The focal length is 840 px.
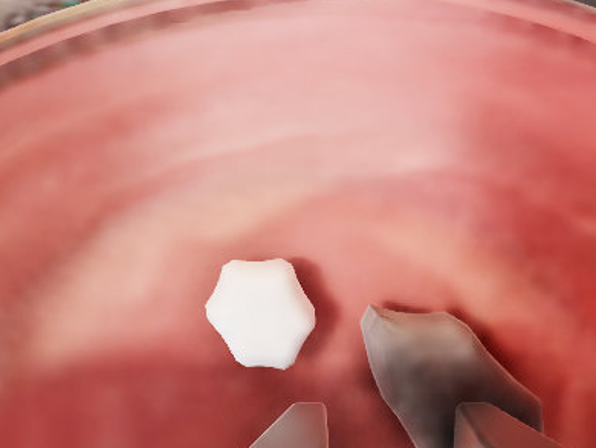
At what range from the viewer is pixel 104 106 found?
87mm

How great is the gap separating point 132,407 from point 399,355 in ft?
0.123

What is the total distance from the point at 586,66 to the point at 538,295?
0.048m

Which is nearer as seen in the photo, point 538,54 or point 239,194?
point 538,54

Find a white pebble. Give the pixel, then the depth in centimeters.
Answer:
(252, 331), 10.4 centimeters

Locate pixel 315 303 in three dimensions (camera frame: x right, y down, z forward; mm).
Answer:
(2, 11, 115)

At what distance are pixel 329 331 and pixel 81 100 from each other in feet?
0.164

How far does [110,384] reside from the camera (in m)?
0.114

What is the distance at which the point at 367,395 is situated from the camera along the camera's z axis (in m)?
0.118

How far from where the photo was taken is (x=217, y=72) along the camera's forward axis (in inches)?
3.39

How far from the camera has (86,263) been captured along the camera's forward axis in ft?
0.363

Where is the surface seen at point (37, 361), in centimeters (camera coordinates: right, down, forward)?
(-3.5, 1.9, 11.2)

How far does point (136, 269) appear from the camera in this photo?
0.111m

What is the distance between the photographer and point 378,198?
11.3 centimetres

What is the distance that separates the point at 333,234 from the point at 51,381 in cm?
4.3

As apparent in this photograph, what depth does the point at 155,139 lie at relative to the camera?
3.84 inches

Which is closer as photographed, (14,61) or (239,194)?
(14,61)

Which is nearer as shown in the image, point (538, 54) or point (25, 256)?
point (538, 54)
